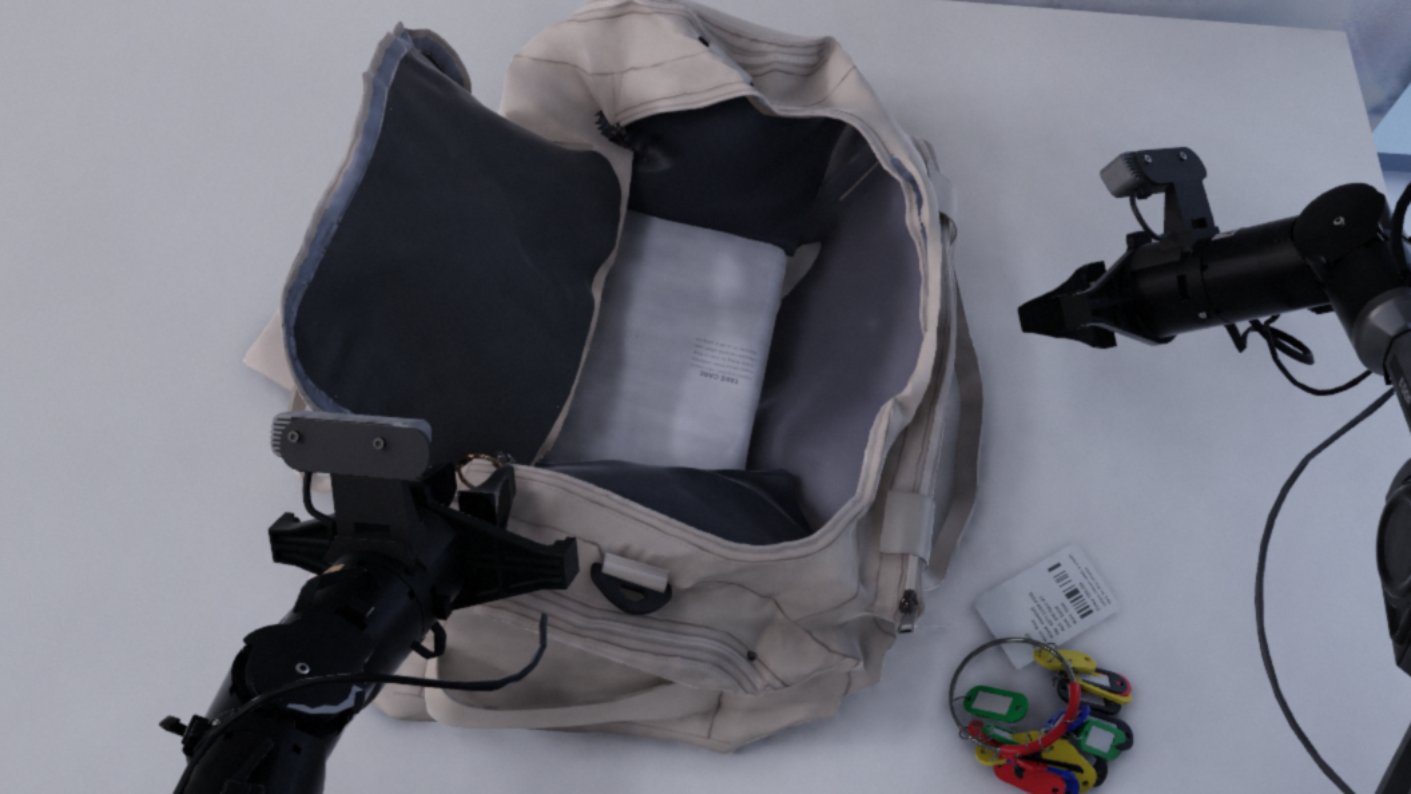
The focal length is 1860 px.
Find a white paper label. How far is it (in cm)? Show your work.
Location: (1053, 586)
Edge pixels: (1026, 569), (1067, 641)
Size in pixels = √((1067 − 1026)² + (641 − 569)²) = 83 px
Actual size ≈ 5.5 cm
Distance from the camera = focal length × actual size / size in pixels = 1860 × 5.5 / 83 = 123.3 cm
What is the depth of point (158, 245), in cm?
125.8
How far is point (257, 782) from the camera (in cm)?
75.3
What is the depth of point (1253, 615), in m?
1.269
